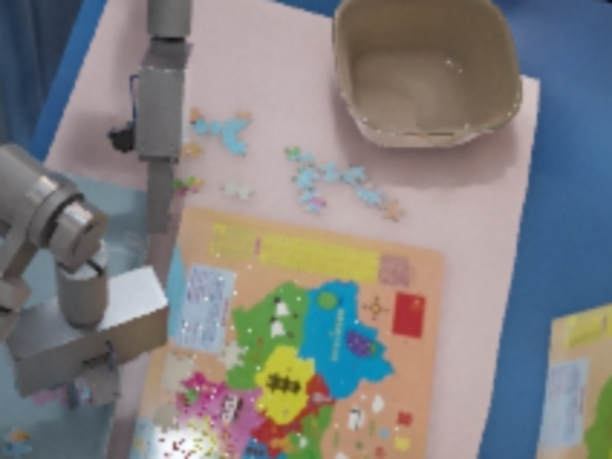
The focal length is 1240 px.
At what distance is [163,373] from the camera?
4.240ft

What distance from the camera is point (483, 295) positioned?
1.392 m

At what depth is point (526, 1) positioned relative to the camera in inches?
63.75

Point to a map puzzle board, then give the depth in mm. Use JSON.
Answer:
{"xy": [275, 353], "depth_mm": 1318}

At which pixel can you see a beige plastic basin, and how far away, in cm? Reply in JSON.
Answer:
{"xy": [469, 73], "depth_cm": 153.1}

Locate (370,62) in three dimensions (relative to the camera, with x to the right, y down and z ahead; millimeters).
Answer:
(78, -202, 1532)

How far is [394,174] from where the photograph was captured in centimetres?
145.9

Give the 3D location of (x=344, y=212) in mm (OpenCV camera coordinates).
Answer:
(44, -19, 1425)

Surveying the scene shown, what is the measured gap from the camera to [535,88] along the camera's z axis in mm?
1549

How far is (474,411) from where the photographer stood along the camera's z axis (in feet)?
4.330

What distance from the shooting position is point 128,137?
1.236 metres

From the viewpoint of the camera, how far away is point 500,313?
1.383 metres
